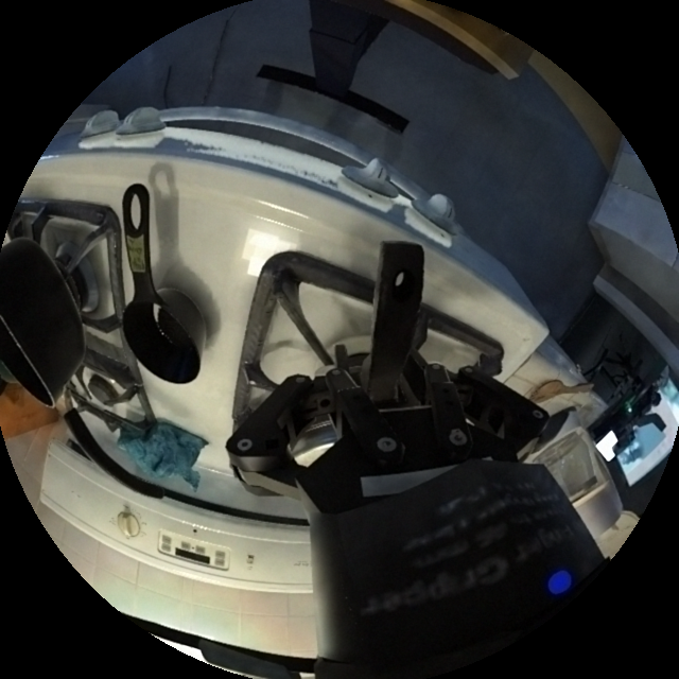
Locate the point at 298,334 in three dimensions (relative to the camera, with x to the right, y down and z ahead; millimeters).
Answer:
(-42, -5, 246)

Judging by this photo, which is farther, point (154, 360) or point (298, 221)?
point (154, 360)

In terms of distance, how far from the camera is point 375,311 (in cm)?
11.1

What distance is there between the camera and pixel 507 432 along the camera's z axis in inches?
3.17

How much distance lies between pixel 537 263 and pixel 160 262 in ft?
5.520

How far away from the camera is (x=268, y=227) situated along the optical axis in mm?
149

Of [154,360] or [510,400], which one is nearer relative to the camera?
[510,400]

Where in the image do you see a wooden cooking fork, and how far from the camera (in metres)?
(545,392), 0.289 metres

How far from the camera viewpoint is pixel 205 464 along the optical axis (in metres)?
0.424

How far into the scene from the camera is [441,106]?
2.018 feet

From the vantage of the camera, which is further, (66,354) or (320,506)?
(66,354)

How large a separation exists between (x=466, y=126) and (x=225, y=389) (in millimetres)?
1281

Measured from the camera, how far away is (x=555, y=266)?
107.4 centimetres

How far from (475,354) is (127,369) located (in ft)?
1.437

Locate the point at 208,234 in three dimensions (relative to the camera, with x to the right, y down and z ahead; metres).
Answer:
(-0.096, -0.076, 0.147)

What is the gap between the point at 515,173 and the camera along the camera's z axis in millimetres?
769

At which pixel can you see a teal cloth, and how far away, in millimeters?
(164, 458), 263 millimeters

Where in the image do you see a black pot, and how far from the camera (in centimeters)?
(68, 359), 12.9 centimeters

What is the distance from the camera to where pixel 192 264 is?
0.160 metres

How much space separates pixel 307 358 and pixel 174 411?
22.8 centimetres

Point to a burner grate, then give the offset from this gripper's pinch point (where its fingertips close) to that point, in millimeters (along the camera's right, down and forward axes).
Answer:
(323, 275), offset (-36, -56, -7)
